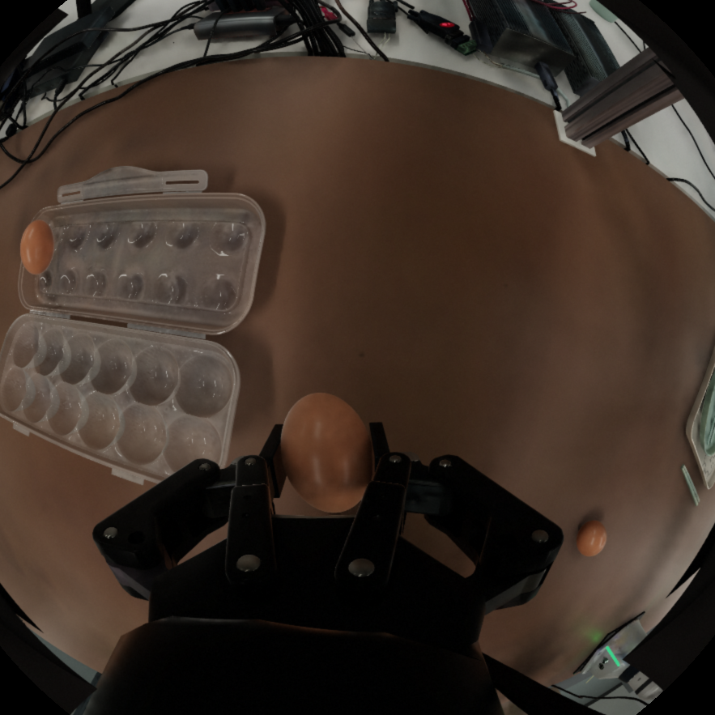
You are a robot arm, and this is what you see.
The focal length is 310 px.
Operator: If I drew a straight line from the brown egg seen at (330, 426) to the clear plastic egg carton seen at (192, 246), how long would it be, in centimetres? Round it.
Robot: Straight line: 20 centimetres.
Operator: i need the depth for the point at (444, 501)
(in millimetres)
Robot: About 107 millimetres from the camera.
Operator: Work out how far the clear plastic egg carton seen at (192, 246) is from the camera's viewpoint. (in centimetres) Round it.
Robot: The camera is 23 centimetres from the clear plastic egg carton seen at (192, 246).
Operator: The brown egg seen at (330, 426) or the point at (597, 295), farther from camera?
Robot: I think the point at (597, 295).
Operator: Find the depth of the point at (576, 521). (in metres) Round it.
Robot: Roughly 0.30 metres.
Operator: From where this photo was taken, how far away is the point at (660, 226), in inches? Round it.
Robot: Depth: 10 inches.
